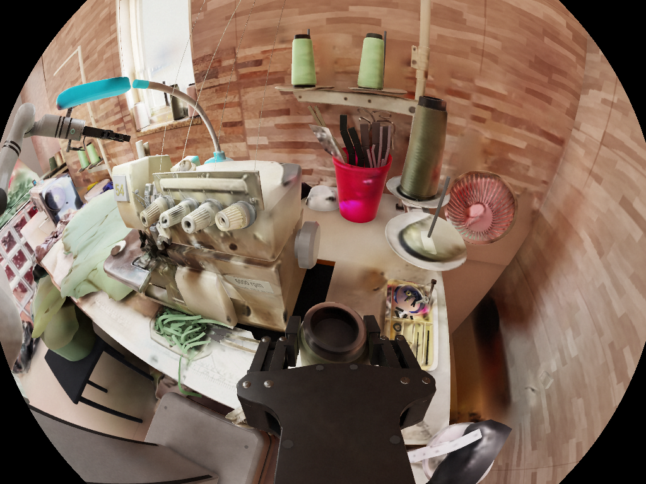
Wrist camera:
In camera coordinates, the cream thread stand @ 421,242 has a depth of 29.5 cm.
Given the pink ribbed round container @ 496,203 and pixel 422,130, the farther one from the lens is the pink ribbed round container @ 496,203.
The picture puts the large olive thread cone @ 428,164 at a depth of 33.1 cm.
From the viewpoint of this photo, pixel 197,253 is 25.4 cm away.
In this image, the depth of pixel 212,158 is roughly 31.0 cm.
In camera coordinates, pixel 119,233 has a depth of 42.7 cm.
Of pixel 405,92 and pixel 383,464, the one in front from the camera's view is pixel 383,464.
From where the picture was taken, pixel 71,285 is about 30.5 cm away.
